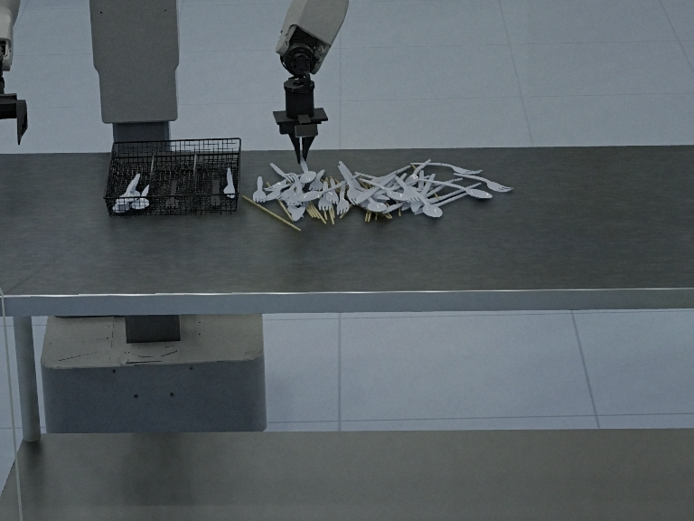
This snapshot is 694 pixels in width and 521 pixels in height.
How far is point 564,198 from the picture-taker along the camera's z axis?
14.564ft

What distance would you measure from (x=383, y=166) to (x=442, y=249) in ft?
1.519

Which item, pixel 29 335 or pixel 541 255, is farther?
pixel 29 335

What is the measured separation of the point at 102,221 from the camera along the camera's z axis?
438.3 cm

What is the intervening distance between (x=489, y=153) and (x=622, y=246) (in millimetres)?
567

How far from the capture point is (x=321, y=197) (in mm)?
4460

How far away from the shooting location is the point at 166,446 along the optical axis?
4.784 meters

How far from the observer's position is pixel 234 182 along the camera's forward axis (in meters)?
4.567

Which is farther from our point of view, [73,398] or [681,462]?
[73,398]

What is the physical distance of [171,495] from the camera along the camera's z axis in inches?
180.41

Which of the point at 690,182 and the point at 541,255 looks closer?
the point at 541,255

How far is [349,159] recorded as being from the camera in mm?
4675

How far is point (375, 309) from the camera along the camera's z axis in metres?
4.044

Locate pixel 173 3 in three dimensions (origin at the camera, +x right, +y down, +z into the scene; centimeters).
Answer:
(-37.1, -54.8, 490.0)

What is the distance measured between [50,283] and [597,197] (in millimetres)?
1081

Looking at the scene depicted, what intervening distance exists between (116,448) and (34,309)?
786 mm

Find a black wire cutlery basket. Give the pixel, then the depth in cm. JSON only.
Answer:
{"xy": [215, 194], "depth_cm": 437.0}

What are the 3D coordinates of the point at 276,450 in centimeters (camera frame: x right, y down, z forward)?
(-14.7, 39.3, 475.3)
